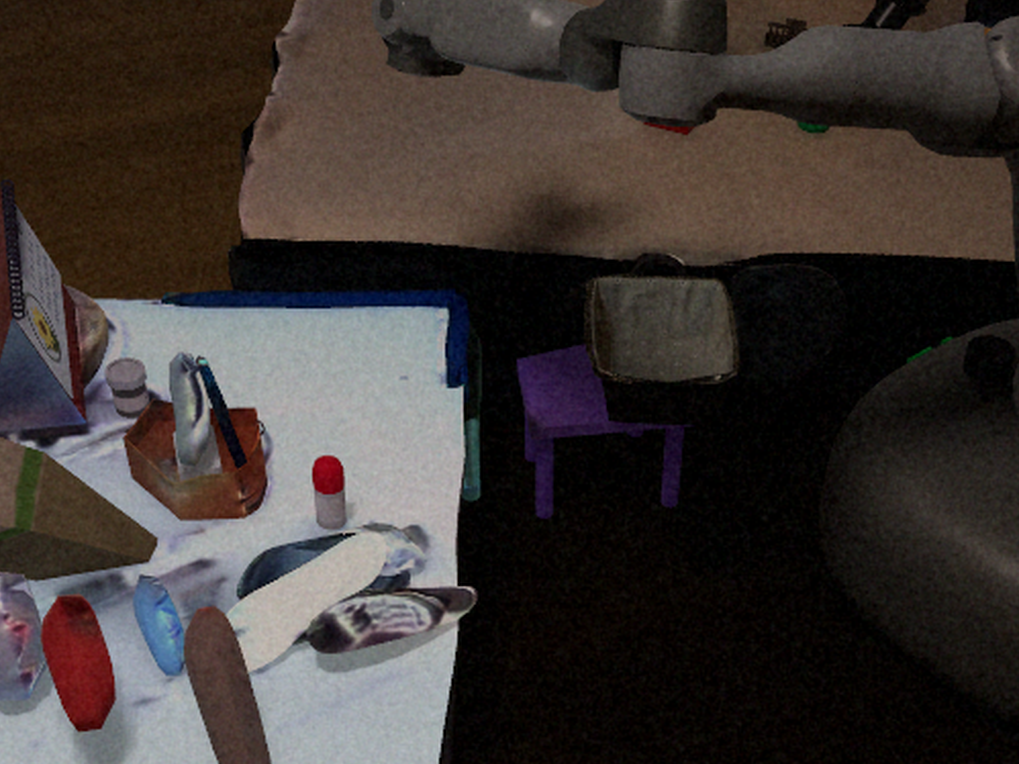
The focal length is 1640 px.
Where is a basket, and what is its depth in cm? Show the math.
Position in the image: (668, 340)
Edges: (584, 340), (736, 340)
Size in the image = 736 − 584 = 152 px
True size ≈ 19.4 cm
Depth = focal length × true size / size in the image = 1640 × 19.4 / 152 = 209.3 cm
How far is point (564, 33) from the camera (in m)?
1.49
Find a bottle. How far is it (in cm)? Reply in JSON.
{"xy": [333, 517], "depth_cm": 178.6}
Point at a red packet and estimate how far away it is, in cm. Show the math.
Position in the image: (78, 656)
Edges: (49, 671), (107, 652)
Size in the image = √((107 − 49)² + (671 − 652)²) = 61 px
True size ≈ 5.4 cm
Depth = focal length × true size / size in the image = 1640 × 5.4 / 61 = 145.2 cm
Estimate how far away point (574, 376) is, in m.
2.18
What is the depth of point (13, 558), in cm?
167.7
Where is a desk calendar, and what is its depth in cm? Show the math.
Position in the image: (43, 346)
Edges: (9, 180), (33, 428)
Size in the image = √((33 − 9)² + (428 − 180)²) = 249 px
True size ≈ 30.1 cm
Depth = focal length × true size / size in the image = 1640 × 30.1 / 249 = 198.2 cm
